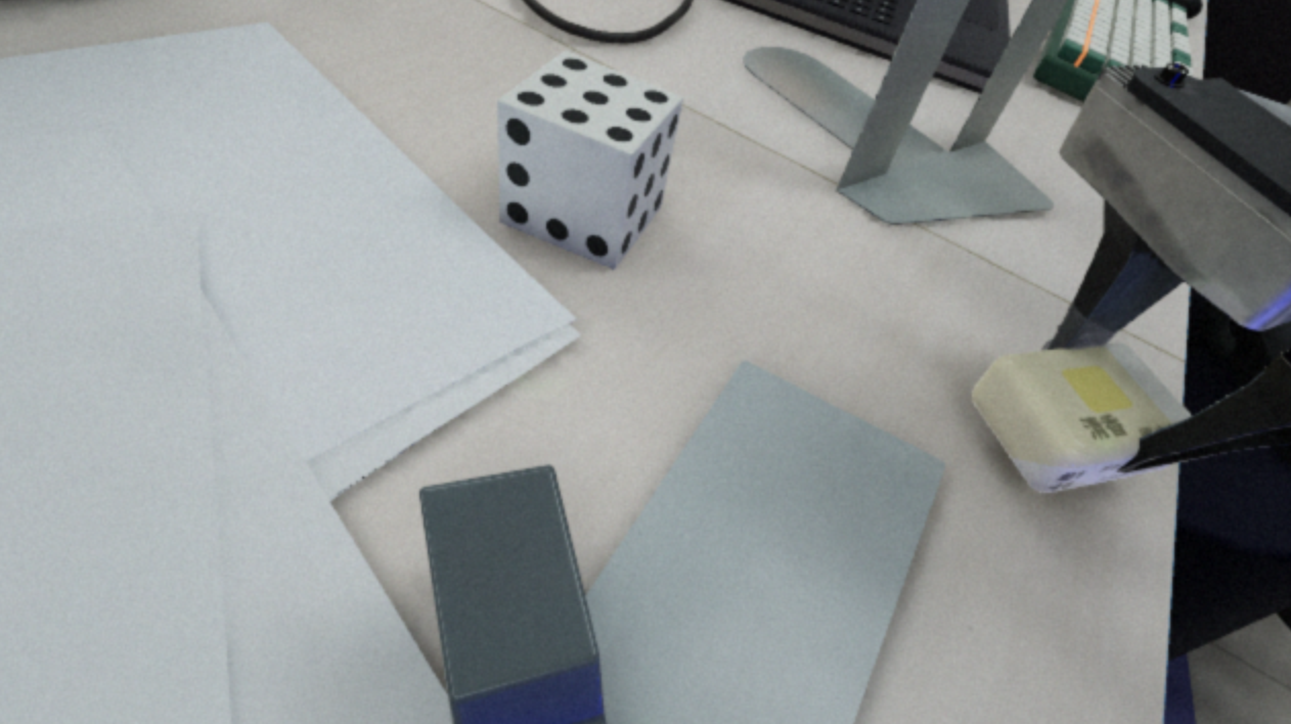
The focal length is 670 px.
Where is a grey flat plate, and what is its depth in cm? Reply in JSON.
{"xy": [725, 682], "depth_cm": 18.8}
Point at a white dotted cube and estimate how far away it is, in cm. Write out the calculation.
Location: (588, 201)
Edge pixels: (544, 241), (613, 69)
Size in pixels = √((613 - 544)² + (241 - 69)²) = 185 px
Actual size ≈ 7.8 cm
Depth = focal length · actual size / size in pixels = 670 · 7.8 / 185 = 28.2 cm
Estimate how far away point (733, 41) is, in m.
0.48
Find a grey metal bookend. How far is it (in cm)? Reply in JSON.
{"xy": [911, 170], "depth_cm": 40.9}
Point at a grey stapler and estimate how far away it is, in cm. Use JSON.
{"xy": [526, 639], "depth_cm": 12.8}
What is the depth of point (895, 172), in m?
0.40
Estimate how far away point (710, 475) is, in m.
0.23
